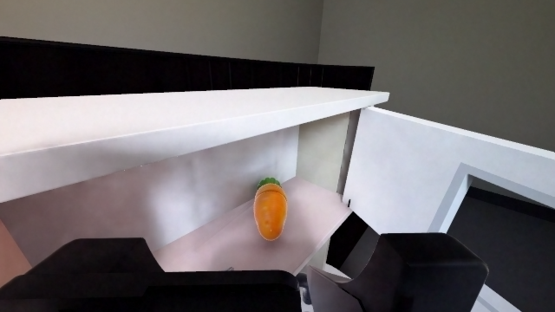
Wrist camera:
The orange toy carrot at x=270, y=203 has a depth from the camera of 19.1 centimetres.
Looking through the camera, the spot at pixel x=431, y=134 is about 14.5 centimetres away.
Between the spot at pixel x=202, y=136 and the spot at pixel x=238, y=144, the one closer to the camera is the spot at pixel x=202, y=136.
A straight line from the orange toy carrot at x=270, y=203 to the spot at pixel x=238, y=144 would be 7.3 centimetres long.
